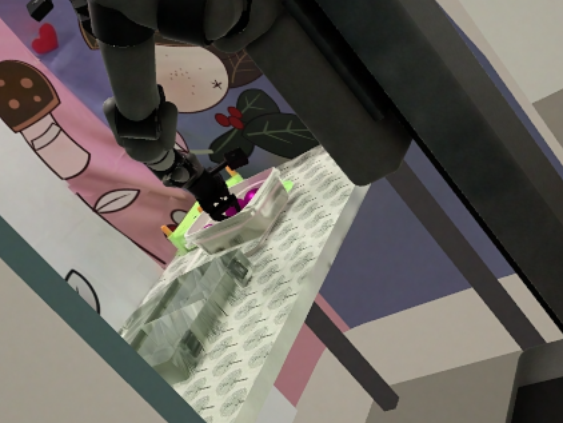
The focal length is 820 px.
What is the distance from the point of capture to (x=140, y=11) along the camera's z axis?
1.044 meters

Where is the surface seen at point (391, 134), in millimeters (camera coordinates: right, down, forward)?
(163, -114, 1202)

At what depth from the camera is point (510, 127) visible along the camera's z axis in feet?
3.865

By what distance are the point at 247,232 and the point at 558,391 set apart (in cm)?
66.7

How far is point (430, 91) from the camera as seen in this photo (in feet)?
3.701

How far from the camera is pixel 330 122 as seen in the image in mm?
1180

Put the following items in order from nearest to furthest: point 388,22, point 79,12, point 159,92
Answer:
1. point 388,22
2. point 159,92
3. point 79,12

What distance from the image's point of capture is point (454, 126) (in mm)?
1148

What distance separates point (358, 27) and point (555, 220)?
15.84 inches

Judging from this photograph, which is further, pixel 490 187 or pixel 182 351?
pixel 182 351

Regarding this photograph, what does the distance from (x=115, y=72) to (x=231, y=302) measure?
482 millimetres

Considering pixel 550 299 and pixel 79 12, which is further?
pixel 79 12

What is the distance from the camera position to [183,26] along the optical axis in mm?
1031

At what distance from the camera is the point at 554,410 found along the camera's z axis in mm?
1515

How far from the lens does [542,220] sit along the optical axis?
1190 mm

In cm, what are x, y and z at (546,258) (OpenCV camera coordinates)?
(39.9, 7.0, 122.8)

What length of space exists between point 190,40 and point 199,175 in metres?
0.627

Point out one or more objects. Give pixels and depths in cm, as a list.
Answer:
- white bin (276, 195): 165.4 cm
